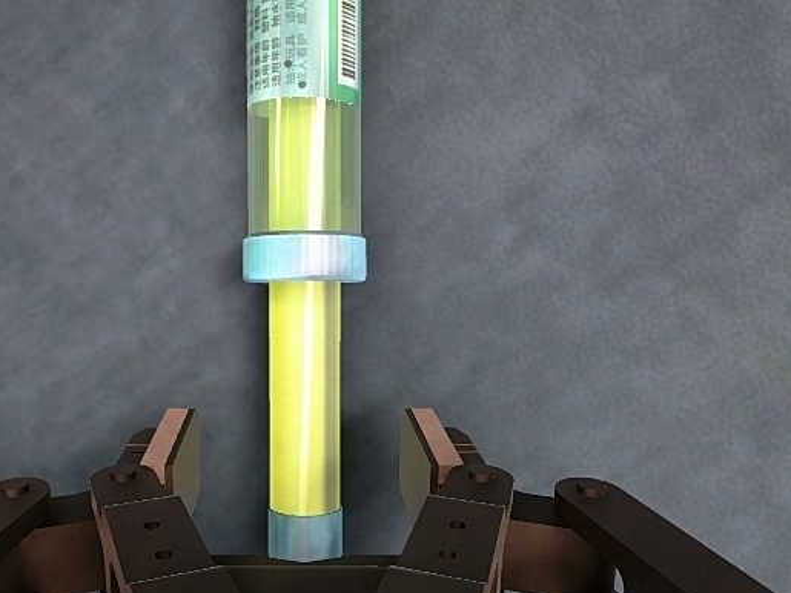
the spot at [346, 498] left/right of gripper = right
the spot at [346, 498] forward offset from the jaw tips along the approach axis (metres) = 0.02
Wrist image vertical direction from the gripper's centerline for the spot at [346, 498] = down
